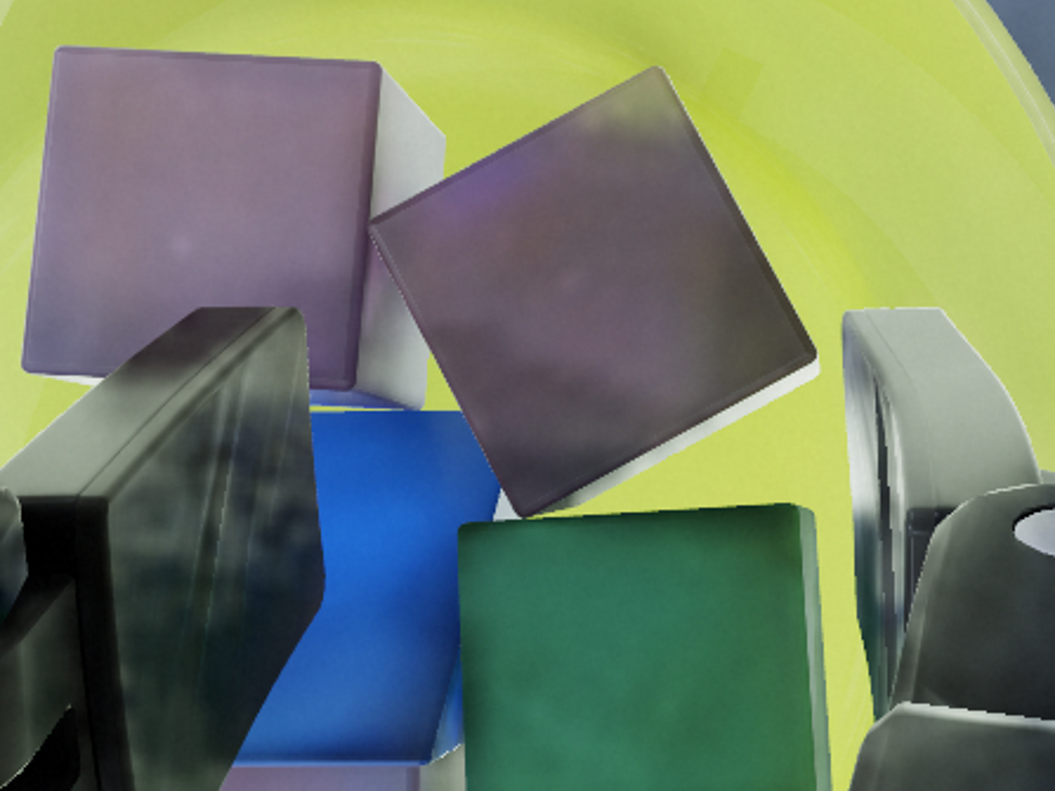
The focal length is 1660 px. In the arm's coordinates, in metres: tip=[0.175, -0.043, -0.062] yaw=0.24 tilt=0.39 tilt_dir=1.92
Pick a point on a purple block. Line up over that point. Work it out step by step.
Purple block: at (595, 369)
Going straight down, the gripper lands at: (604, 459)
Error right in the picture ≈ -0.001 m
Error up in the picture ≈ 0.006 m
Picture right, in the arm's axes = (cos(yaw), sin(yaw)) = (cos(0.24), sin(0.24)) = (0.971, 0.238)
Picture up, in the arm's axes = (-sin(yaw), cos(yaw)) = (-0.238, 0.971)
Move = error right * picture right + error up * picture up = -0.001 * (0.971, 0.238) + 0.006 * (-0.238, 0.971) = (-0.002, 0.006) m
Target = tip + move = (0.175, -0.043) + (-0.002, 0.006) = (0.173, -0.037) m
Length of the move = sqrt((-0.002)^2 + 0.006^2) = 0.006 m
Lined up already (within 0.02 m)? 0.006 < 0.02, so yes
